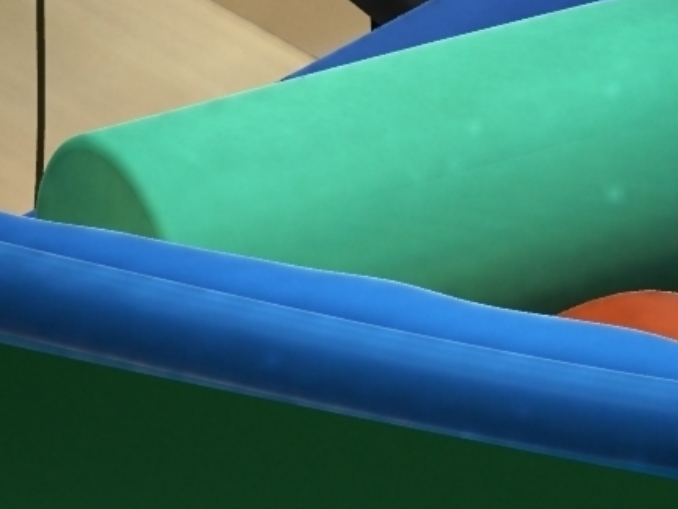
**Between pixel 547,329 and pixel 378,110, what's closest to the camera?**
pixel 547,329

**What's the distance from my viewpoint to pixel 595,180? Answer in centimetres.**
~52cm

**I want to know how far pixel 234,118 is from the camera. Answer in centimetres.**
~51cm

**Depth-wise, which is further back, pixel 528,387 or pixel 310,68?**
pixel 310,68

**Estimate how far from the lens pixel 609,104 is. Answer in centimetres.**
~52cm

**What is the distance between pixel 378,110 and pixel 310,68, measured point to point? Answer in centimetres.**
~6cm

